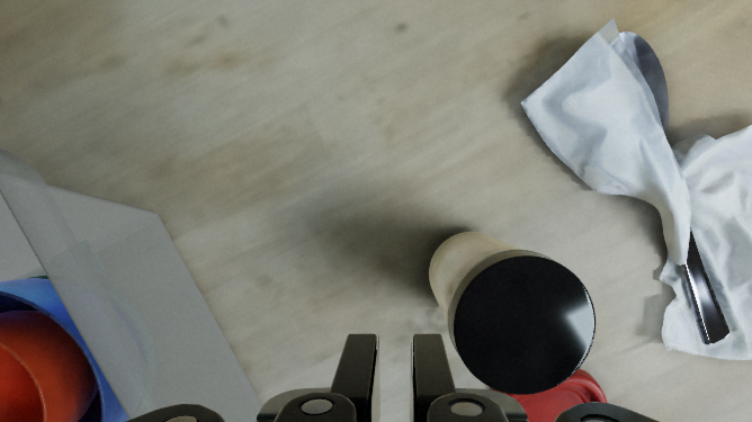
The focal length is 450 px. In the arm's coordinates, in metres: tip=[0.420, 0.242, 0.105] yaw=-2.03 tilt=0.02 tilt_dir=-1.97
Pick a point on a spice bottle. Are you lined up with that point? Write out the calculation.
Spice bottle: pixel (450, 251)
Where the gripper would land: (389, 270)
Gap right in the picture ≈ 0.030 m
Gap up in the picture ≈ 0.017 m
Picture right, in the arm's axes = (cos(yaw), sin(yaw)) = (cos(-2.03), sin(-2.03)) = (-0.443, -0.896)
Picture up, in the arm's axes = (-sin(yaw), cos(yaw)) = (0.896, -0.443)
Move = gap right × picture right + gap up × picture up = 0.030 × (-0.443, -0.896) + 0.017 × (0.896, -0.443) = (0.002, -0.034) m
Target = tip + move = (0.420, 0.242) + (0.002, -0.034) = (0.422, 0.208) m
Distance to move = √(0.002² + (-0.034)²) = 0.034 m
Lined up (within 0.02 m)? 0.034 ≥ 0.02, so no
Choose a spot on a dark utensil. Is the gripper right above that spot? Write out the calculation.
Dark utensil: pixel (698, 287)
Where the gripper would land: (389, 270)
Gap right in the picture ≈ 0.176 m
Gap up in the picture ≈ -0.008 m
Picture right, in the arm's axes = (cos(yaw), sin(yaw)) = (cos(-2.03), sin(-2.03)) = (-0.443, -0.896)
Picture up, in the arm's axes = (-sin(yaw), cos(yaw)) = (0.896, -0.443)
Move = gap right × picture right + gap up × picture up = 0.176 × (-0.443, -0.896) + (-0.008) × (0.896, -0.443) = (-0.085, -0.154) m
Target = tip + move = (0.420, 0.242) + (-0.085, -0.154) = (0.335, 0.088) m
Distance to move = √((-0.085)² + (-0.154)²) = 0.176 m
Lined up (within 0.02 m)? 0.176 ≥ 0.02, so no
